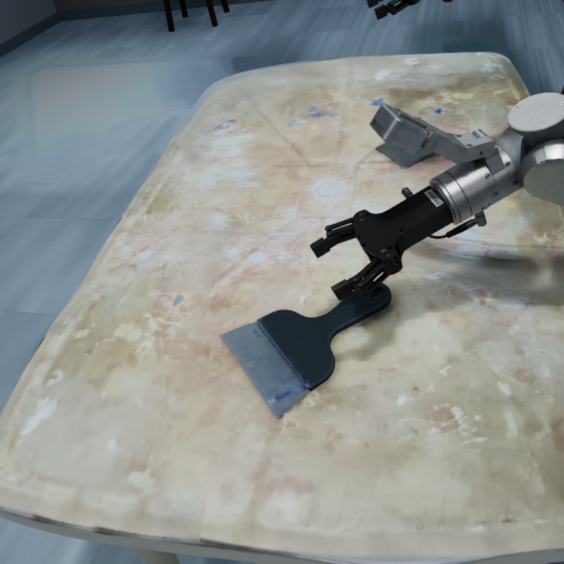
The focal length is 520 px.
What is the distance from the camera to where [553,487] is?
513mm

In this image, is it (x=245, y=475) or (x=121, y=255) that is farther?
(x=121, y=255)

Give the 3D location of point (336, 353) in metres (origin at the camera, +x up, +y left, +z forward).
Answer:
(-0.094, -0.071, 0.680)

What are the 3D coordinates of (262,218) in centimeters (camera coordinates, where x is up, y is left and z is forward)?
(11.4, 3.6, 93.4)

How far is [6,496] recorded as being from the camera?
0.601m

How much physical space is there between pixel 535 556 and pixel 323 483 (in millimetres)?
209

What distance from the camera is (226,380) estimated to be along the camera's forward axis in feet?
2.216

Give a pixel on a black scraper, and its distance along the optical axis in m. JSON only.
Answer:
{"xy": [263, 350], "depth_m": 0.698}

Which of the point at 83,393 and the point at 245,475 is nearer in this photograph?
the point at 245,475

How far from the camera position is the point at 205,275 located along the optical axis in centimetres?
84.1

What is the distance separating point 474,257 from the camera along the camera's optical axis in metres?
0.774

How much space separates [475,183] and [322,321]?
27.8 cm

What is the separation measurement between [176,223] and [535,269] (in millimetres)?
610

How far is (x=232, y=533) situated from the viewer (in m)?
0.530

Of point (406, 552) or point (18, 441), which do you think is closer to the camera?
point (406, 552)

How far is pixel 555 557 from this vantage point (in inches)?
19.31

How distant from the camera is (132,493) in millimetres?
577

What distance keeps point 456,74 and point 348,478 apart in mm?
1067
